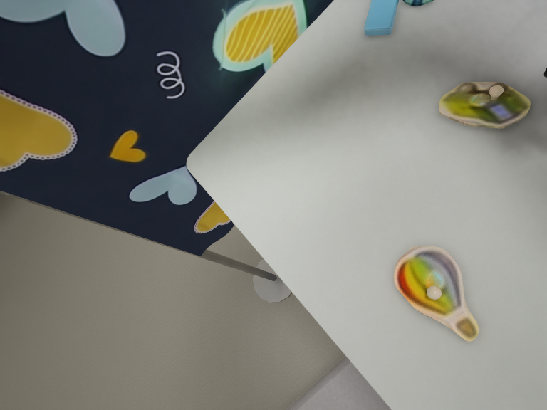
Q: Depth-wise, which is further back, the blue rectangular block at <380, 8> or the surface at <243, 81>? Answer in a sentence.
A: Looking at the blue rectangular block at <380, 8> and the surface at <243, 81>, the one further back is the surface at <243, 81>.
Q: Say the depth of the surface at <236, 44>. Answer in a sentence.
A: In camera coordinates, the surface at <236, 44> has a depth of 38.0 cm.
Q: Could you estimate how far the surface at <159, 188> is from the camera? Answer in a sentence.
A: The z-distance from the camera to the surface at <159, 188> is 46.2 cm.
Q: Work out which of the surface at <176, 231> and the surface at <60, 113> is closer to the camera. Answer in a sentence.
A: Of the surface at <176, 231> and the surface at <60, 113>, the shallower in depth is the surface at <60, 113>.
Q: What's the camera depth reading for the surface at <409, 1>? Answer in a sentence.
A: The distance between the lens and the surface at <409, 1> is 34.8 cm.
